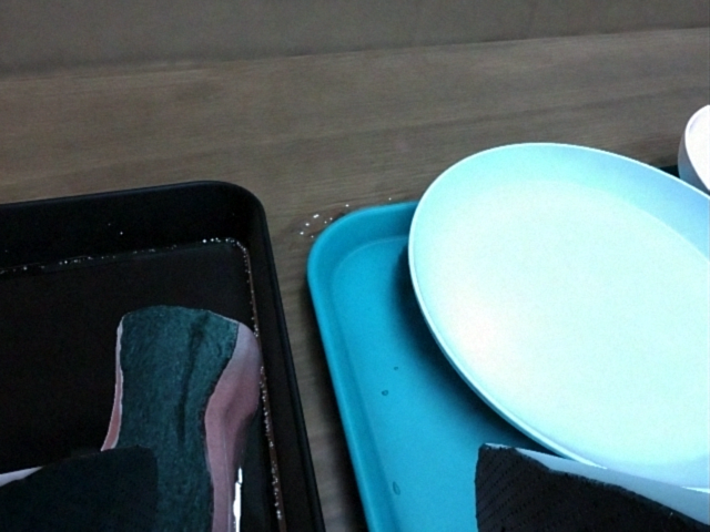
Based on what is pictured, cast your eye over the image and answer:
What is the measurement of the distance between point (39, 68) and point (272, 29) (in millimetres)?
209

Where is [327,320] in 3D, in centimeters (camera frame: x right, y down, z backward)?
(-1.2, 2.4, -17.8)

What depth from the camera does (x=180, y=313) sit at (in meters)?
0.160

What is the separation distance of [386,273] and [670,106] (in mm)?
358

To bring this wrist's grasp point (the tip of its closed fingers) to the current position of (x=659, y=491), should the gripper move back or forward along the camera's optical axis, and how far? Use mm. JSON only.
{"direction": "back", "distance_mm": 34}

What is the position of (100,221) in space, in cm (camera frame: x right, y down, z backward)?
(-12.6, -2.2, -20.1)

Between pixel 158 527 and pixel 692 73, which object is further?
pixel 692 73

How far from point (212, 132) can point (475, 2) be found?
12.79 inches

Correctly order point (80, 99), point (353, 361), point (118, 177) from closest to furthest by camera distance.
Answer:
1. point (353, 361)
2. point (118, 177)
3. point (80, 99)

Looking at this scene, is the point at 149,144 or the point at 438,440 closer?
the point at 438,440

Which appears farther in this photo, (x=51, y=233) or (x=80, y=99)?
(x=80, y=99)

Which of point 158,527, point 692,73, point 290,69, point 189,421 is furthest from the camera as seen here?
point 692,73

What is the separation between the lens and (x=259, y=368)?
0.547ft

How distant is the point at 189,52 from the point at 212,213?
0.850ft

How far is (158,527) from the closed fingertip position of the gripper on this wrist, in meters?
0.081

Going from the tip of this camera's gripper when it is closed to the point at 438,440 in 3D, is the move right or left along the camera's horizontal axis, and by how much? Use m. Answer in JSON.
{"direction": "right", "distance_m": 0.040}

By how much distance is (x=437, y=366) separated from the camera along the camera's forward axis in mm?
183

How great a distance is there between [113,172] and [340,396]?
227 millimetres

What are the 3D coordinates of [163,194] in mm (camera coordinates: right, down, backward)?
(-95, -36, -202)

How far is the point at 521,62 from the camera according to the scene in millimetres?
438

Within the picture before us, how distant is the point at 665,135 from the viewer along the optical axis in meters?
0.344

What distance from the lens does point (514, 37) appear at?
0.480 metres

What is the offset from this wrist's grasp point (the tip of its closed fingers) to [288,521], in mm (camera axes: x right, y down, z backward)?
(-15, 46, -65)

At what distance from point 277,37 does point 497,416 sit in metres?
0.395

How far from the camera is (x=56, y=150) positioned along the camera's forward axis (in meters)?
0.288

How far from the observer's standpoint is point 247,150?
0.299 m

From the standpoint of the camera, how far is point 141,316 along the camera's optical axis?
15.7cm
